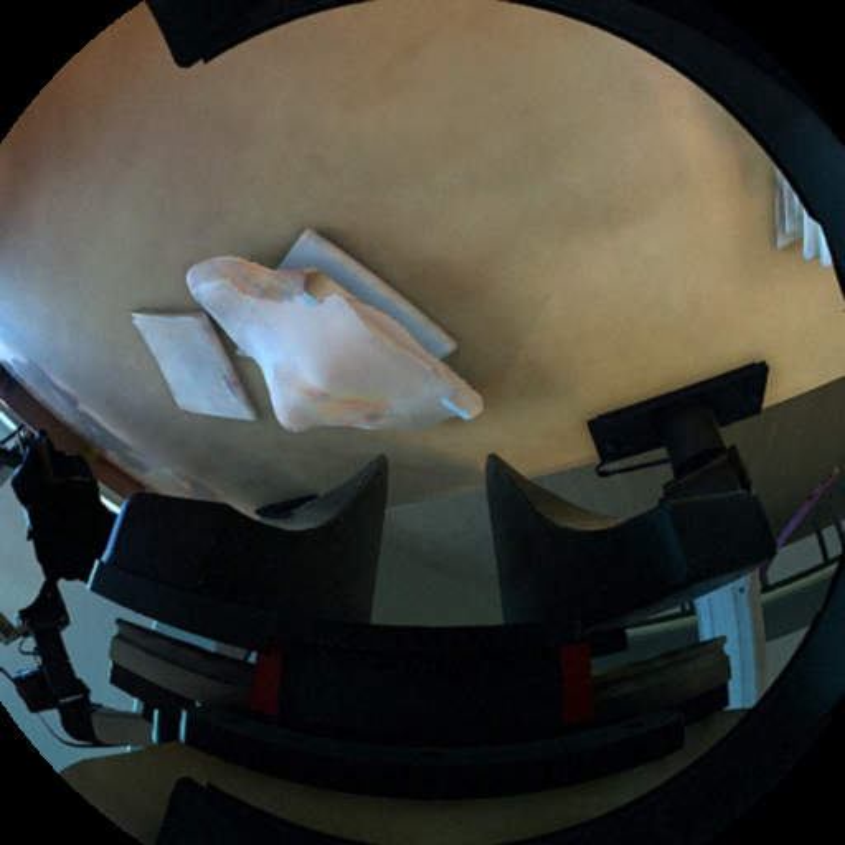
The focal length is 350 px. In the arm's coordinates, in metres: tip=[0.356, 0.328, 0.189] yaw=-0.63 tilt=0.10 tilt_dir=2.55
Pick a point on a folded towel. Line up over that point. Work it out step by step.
Folded towel: pixel (202, 352)
Where the gripper would land: (456, 279)
Offset right in the picture ≈ -0.256 m
Offset up in the picture ≈ -0.065 m
Picture right, in the arm's axes = (cos(yaw), sin(yaw)) = (cos(-0.63), sin(-0.63)) = (0.808, -0.589)
Picture up, in the arm's axes = (-sin(yaw), cos(yaw)) = (0.589, 0.808)
Move = offset right × picture right + offset up × picture up = -0.256 × (0.808, -0.589) + (-0.065) × (0.589, 0.808) = (-0.245, 0.098) m
Target = tip + move = (0.356, 0.328) + (-0.245, 0.098) = (0.111, 0.426) m
Distance to move = √((-0.245)² + 0.098²) = 0.264 m
Lined up before the move (within 0.02 m)? 0.264 ≥ 0.02, so no
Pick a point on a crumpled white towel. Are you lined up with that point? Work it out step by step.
Crumpled white towel: pixel (335, 335)
Where the gripper would land: (456, 279)
Offset right in the picture ≈ -0.075 m
Offset up in the picture ≈ -0.011 m
Picture right, in the arm's axes = (cos(yaw), sin(yaw)) = (cos(-0.63), sin(-0.63)) = (0.808, -0.589)
Picture up, in the arm's axes = (-sin(yaw), cos(yaw)) = (0.589, 0.808)
Move = offset right × picture right + offset up × picture up = -0.075 × (0.808, -0.589) + (-0.011) × (0.589, 0.808) = (-0.067, 0.035) m
Target = tip + move = (0.356, 0.328) + (-0.067, 0.035) = (0.289, 0.363) m
Distance to move = √((-0.067)² + 0.035²) = 0.076 m
Lined up (within 0.02 m)? 0.076 ≥ 0.02, so no
